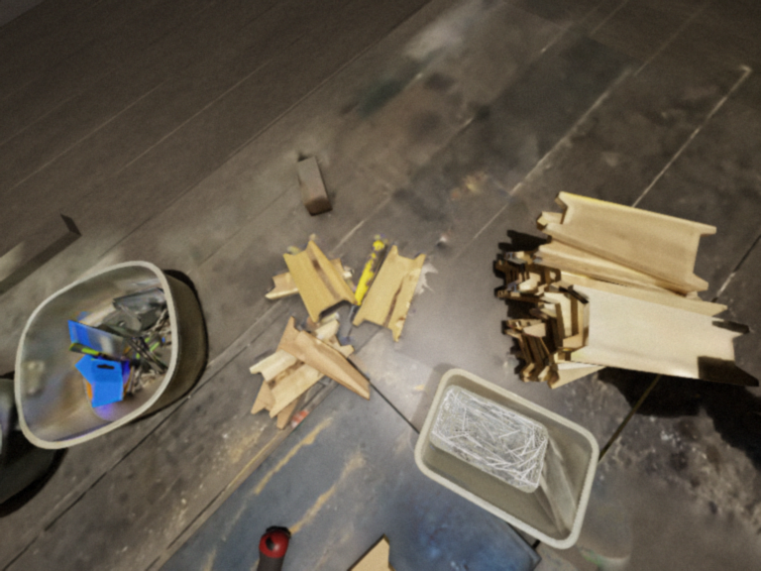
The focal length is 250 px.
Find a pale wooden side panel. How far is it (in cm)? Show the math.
Location: (640, 328)
Opposite edges: (658, 373), (667, 306)
Span in pixels = sqrt((667 - 658)**2 + (373 - 306)**2) = 68 px
Actual span ~ 7.0 cm
Distance from the camera = focal length * actual span / span in pixels = 250 * 7.0 / 68 = 25.7 cm
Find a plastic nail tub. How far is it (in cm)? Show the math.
Location: (548, 513)
Opposite edges: (485, 509), (535, 403)
Span in pixels = sqrt((535 - 485)**2 + (509 - 403)**2) = 117 px
Actual span ~ 12.7 cm
Distance from the camera = focal length * actual span / span in pixels = 250 * 12.7 / 117 = 27.1 cm
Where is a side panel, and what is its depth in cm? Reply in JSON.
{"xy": [678, 242], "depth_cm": 26.1}
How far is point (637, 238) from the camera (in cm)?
26.6
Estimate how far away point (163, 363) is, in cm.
41.2
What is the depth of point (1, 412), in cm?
33.0
